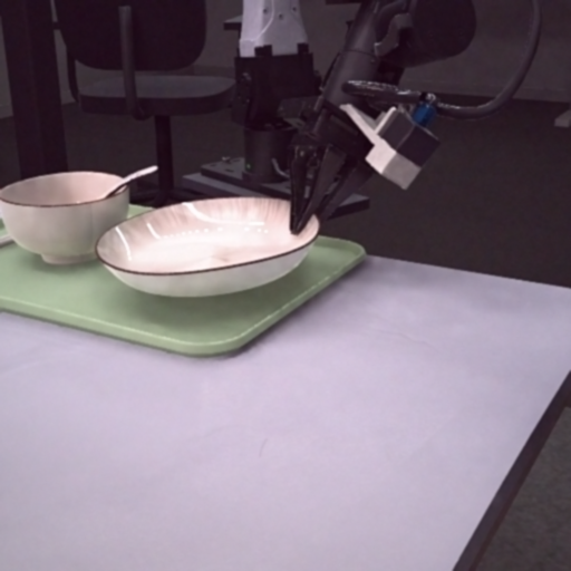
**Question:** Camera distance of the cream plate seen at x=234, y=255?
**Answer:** 725 millimetres

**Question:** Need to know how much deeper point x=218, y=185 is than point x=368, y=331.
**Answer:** 360 millimetres

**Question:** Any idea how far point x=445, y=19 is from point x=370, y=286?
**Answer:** 222 millimetres

